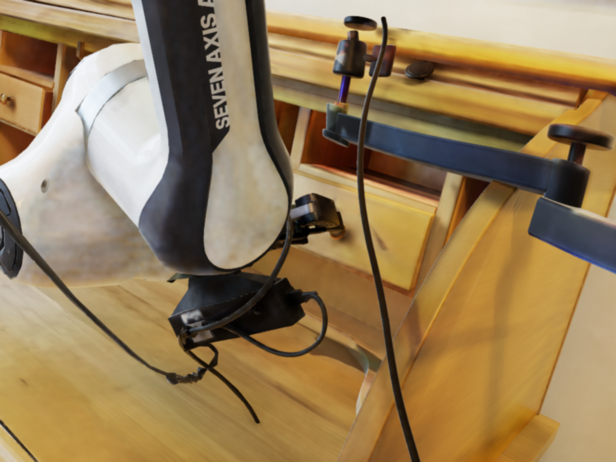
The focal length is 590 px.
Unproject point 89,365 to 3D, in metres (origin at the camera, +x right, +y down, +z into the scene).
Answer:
(-0.243, 0.150, 0.664)

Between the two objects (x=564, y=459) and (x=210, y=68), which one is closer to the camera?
(x=210, y=68)

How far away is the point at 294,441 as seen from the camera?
60.8 cm

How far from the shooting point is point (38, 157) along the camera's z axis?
1.225 feet

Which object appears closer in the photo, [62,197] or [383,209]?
[62,197]

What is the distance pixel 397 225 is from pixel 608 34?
366 millimetres

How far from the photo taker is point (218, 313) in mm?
502

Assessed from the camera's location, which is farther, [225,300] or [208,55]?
[225,300]

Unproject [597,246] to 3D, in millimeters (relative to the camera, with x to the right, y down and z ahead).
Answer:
(166, 9, 342)

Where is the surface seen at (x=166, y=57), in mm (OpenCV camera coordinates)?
(-64, -78, 268)

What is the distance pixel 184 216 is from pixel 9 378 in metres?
0.406

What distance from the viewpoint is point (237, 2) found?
0.900 feet

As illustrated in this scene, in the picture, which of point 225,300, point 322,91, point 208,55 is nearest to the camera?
point 208,55

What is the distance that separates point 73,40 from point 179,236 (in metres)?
0.842

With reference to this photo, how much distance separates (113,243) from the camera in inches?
15.92

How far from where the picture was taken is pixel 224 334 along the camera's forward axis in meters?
0.508

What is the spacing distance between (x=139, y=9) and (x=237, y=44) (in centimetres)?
4.7

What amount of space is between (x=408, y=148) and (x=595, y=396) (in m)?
0.502

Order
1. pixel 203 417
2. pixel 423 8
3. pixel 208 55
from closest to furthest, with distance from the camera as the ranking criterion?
pixel 208 55, pixel 203 417, pixel 423 8

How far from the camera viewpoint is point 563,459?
2.622ft

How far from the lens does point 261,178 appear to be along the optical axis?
0.334 metres

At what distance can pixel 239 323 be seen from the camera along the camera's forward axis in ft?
1.624
